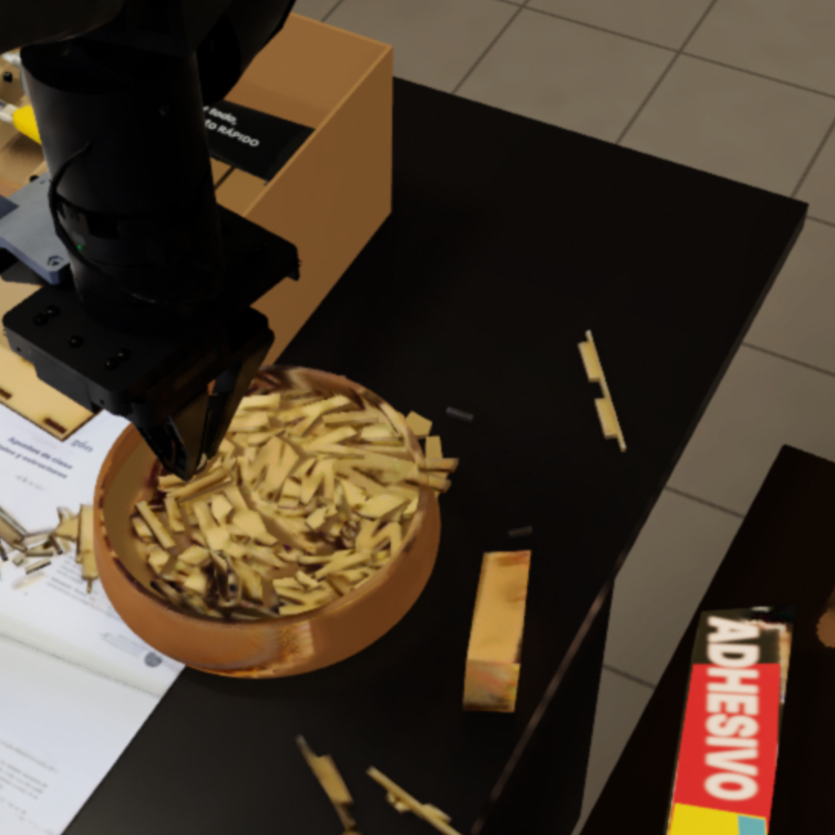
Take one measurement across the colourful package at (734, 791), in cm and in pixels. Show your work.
Actual size ~ 4.7 cm
Opposite edges: (671, 781), (772, 797)
Apparent size = sqrt((772 - 671)**2 + (797 - 781)**2) = 102 px
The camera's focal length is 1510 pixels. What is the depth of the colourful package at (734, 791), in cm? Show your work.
Depth = focal length * actual size / apparent size = 1510 * 4.7 / 102 = 69.6 cm
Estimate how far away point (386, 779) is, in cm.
65.1
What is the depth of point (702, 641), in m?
0.756
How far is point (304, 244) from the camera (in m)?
0.772
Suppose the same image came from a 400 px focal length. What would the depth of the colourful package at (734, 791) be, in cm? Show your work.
Depth = focal length * actual size / apparent size = 400 * 4.7 / 102 = 18.4 cm
